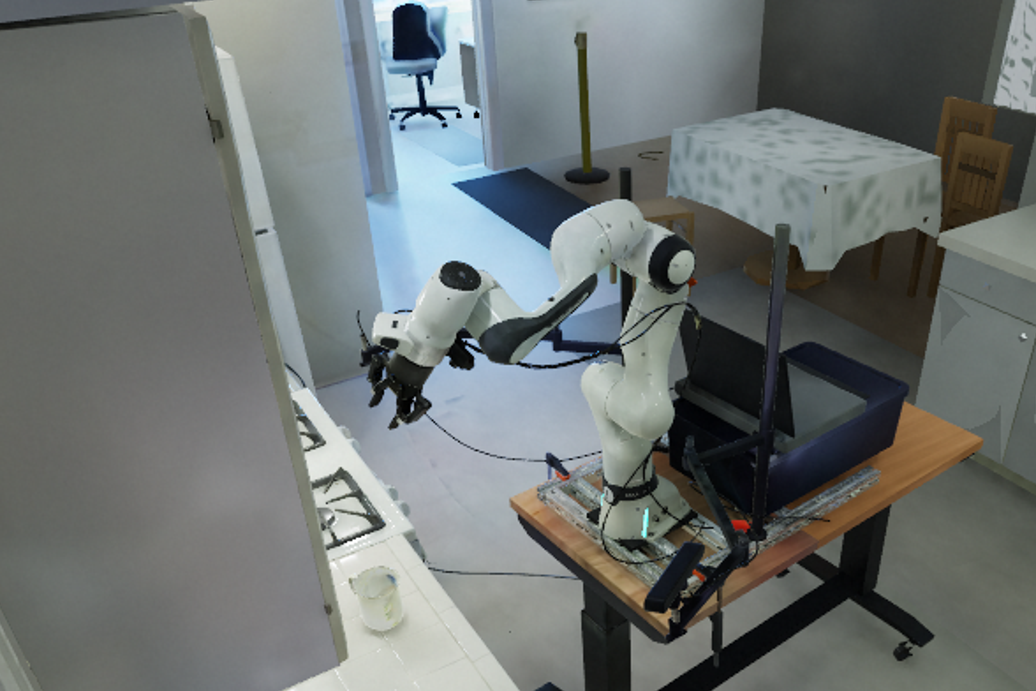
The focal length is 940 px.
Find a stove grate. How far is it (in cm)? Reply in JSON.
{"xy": [328, 480], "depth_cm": 225.5}
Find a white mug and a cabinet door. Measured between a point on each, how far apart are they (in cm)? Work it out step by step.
White mug: at (370, 601), depth ≈ 176.8 cm
Cabinet door: at (286, 406), depth ≈ 94.7 cm
Offset in the image plane ≈ 34.6 cm
Depth offset = 176.8 - 94.7 = 82.1 cm
Distance = √(offset in the image plane² + depth offset²) = √(34.6² + 82.1²) = 89.1 cm
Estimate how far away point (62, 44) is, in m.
0.71
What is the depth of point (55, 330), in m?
0.80
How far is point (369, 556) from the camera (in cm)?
202.0
